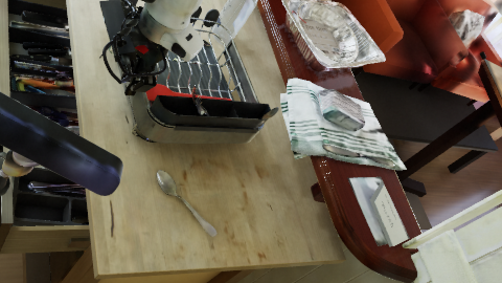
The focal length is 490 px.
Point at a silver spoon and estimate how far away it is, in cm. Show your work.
Location: (168, 190)
Opposite edges: (156, 174), (216, 233)
Size in the image = sqrt((216 - 156)^2 + (233 - 174)^2) = 84 px
Physical size ≈ 19.1 cm
Depth = focal length * physical size / size in the image = 490 * 19.1 / 84 = 111.4 cm
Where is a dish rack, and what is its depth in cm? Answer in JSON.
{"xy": [236, 66], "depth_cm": 135.5}
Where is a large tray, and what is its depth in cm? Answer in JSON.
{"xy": [367, 45], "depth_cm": 158.2}
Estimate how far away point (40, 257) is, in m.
1.453
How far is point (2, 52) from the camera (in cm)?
111.9
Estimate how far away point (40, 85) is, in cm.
128.2
